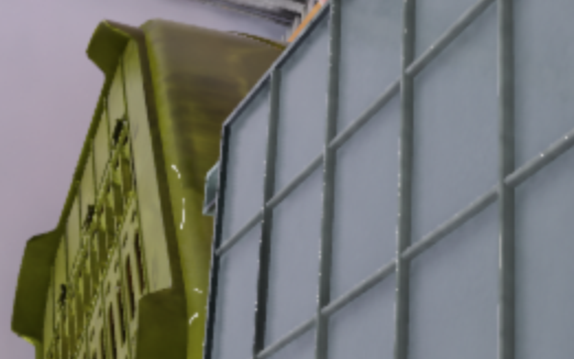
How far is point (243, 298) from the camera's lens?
0.43 m

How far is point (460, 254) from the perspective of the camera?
28.9 centimetres

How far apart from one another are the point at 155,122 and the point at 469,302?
1.293ft

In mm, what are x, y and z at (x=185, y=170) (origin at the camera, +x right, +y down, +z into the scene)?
(-47, -4, 612)

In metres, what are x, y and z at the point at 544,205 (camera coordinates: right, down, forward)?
(0.052, 0.005, 0.258)

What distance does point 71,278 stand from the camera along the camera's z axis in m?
0.79

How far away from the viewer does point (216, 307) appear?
454 mm

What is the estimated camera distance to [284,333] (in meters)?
0.39

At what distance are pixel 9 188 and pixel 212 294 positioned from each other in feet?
1.71

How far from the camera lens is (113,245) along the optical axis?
0.69 meters

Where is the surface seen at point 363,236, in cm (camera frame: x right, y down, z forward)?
(2.0, 1.5, 34.5)

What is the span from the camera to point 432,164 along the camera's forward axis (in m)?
0.31

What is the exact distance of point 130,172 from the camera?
0.71 metres

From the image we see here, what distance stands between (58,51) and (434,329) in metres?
0.75

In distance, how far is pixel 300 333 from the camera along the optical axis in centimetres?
37.2
